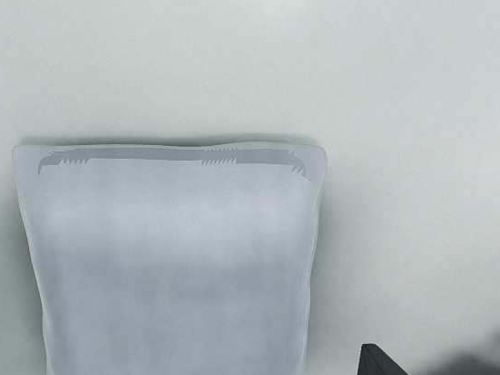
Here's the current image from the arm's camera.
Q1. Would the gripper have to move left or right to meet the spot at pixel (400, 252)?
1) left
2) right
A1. 2)

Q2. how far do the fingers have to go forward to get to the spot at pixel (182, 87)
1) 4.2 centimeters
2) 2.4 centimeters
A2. 1)

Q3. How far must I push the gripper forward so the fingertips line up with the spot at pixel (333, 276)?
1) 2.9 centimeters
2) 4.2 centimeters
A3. 2)

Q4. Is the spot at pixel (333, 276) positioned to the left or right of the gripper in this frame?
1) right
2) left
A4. 1)

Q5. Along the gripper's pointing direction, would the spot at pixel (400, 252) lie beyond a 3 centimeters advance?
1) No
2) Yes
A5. 2)

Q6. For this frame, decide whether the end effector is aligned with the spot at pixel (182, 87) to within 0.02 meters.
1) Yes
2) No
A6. 2)

